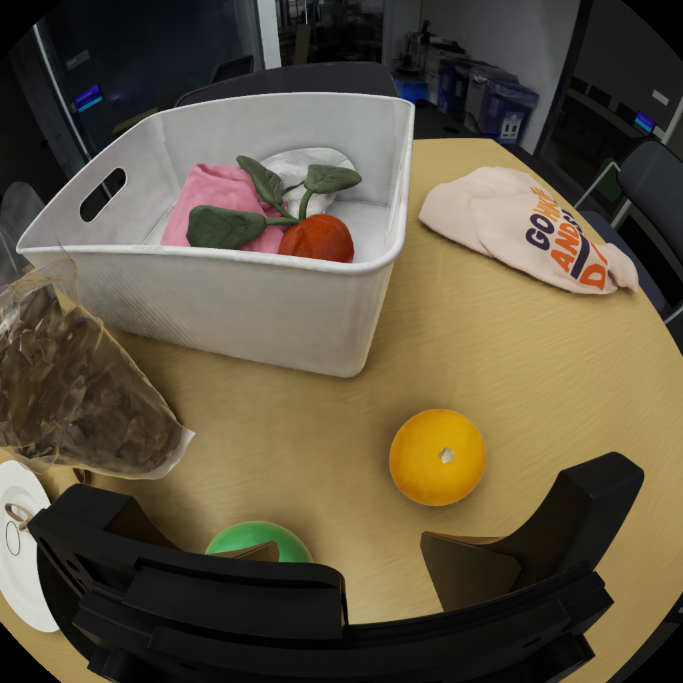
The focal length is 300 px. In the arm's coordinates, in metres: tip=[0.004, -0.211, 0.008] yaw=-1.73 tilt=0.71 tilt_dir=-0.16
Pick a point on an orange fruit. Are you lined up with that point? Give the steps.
Orange fruit: at (432, 465)
Where the gripper would land if lowered straight down: (347, 524)
Gap right in the image: about 0.059 m
Gap up in the image: about 0.042 m
Image right, in the arm's axes = (cos(yaw), sin(yaw)) = (cos(-1.73), sin(-1.73)) = (-0.159, -0.987)
Image up, in the arm's axes = (-sin(yaw), cos(yaw)) = (0.987, -0.159)
Move = gap right * image right + gap up * image up = 0.059 * (-0.159, -0.987) + 0.042 * (0.987, -0.159) = (0.032, -0.065) m
New position = tip + move = (0.004, -0.211) + (0.032, -0.065) = (0.036, -0.276) m
Distance to move = sqrt(0.032^2 + (-0.065)^2) = 0.072 m
Lined up (within 0.02 m)? 0.072 >= 0.02, so no
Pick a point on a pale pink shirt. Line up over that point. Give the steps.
Pale pink shirt: at (516, 224)
Where the gripper would land if lowered straight down: (347, 524)
Gap right in the image: about 0.243 m
Gap up in the image: about 0.309 m
Image right, in the arm's axes = (cos(yaw), sin(yaw)) = (cos(-1.73), sin(-1.73)) = (-0.159, -0.987)
Image up, in the arm's axes = (-sin(yaw), cos(yaw)) = (0.987, -0.159)
Move = gap right * image right + gap up * image up = 0.243 * (-0.159, -0.987) + 0.309 * (0.987, -0.159) = (0.266, -0.289) m
New position = tip + move = (0.004, -0.211) + (0.266, -0.289) = (0.270, -0.500) m
Distance to move = sqrt(0.266^2 + (-0.289)^2) = 0.393 m
Already lined up (within 0.02 m)? 0.393 >= 0.02, so no
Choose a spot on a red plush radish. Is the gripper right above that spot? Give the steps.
Red plush radish: at (317, 232)
Where the gripper would land if lowered straight down: (347, 524)
Gap right in the image: about -0.013 m
Gap up in the image: about 0.244 m
Image right, in the arm's axes = (cos(yaw), sin(yaw)) = (cos(-1.73), sin(-1.73)) = (-0.159, -0.987)
Image up, in the arm's axes = (-sin(yaw), cos(yaw)) = (0.987, -0.159)
Move = gap right * image right + gap up * image up = -0.013 * (-0.159, -0.987) + 0.244 * (0.987, -0.159) = (0.243, -0.026) m
New position = tip + move = (0.004, -0.211) + (0.243, -0.026) = (0.247, -0.237) m
Distance to move = sqrt(0.243^2 + (-0.026)^2) = 0.244 m
Lined up (within 0.02 m)? 0.244 >= 0.02, so no
